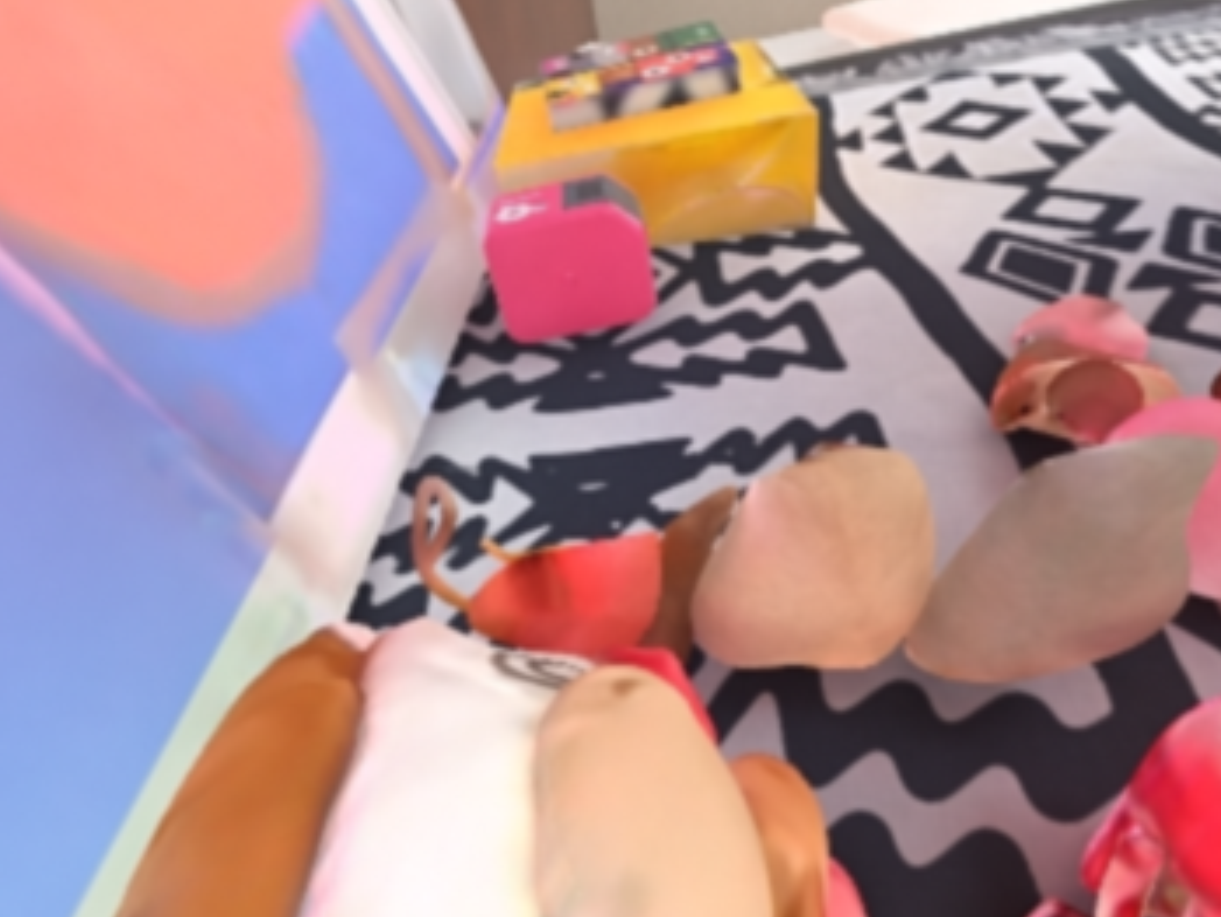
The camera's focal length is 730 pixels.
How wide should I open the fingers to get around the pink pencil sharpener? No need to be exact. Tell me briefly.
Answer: Close to 0.08m.
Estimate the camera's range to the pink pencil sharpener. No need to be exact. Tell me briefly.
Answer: Approximately 0.35m.
